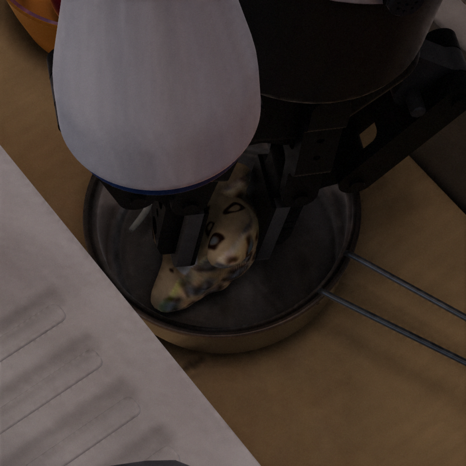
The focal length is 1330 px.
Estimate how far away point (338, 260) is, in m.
0.457
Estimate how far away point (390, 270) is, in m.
0.485
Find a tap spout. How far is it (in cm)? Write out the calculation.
Location: (156, 92)
Opposite edges: (54, 97), (260, 97)
Span in the image = 260 - 54 = 206 px
Real span ≈ 3.5 cm
Distance from the camera = focal length × real span / span in the image = 1330 × 3.5 / 206 = 22.6 cm
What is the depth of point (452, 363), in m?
0.467
